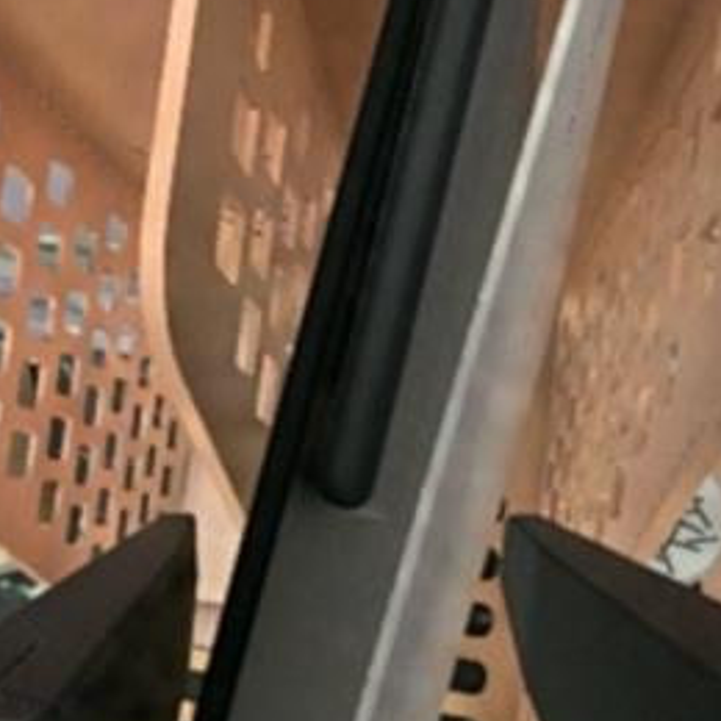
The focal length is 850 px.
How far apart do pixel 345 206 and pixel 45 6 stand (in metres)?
0.158

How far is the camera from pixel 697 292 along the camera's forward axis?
0.492 feet

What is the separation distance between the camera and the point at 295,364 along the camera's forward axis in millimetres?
70

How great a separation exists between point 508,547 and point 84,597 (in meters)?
0.055

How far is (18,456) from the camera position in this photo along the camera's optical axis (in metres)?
0.367

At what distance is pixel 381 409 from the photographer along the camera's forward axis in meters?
0.069

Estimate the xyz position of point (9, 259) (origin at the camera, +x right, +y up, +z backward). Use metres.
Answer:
(-0.193, 0.054, -0.455)

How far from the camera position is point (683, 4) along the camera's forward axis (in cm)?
17.8

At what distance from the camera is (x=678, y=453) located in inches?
5.61

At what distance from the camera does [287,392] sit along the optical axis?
69 millimetres

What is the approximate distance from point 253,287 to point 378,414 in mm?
106

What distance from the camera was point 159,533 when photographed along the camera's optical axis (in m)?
0.096

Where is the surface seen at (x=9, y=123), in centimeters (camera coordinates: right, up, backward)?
(-9.3, 6.1, -22.3)

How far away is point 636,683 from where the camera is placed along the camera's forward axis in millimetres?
76

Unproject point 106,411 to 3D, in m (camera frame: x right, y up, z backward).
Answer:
(-0.091, -0.019, -0.293)
